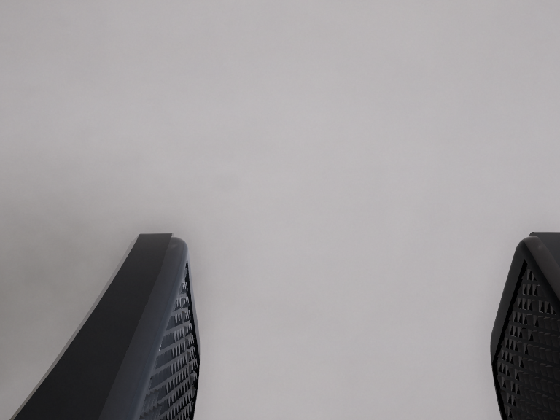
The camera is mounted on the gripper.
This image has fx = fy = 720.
Checking: how far is the surface at (x=243, y=306) from my camera right now? -> 133mm
How far back from the lens is the surface at (x=6, y=106)? -> 121mm
What's the distance to the surface at (x=314, y=18) from the camera position? -> 121mm
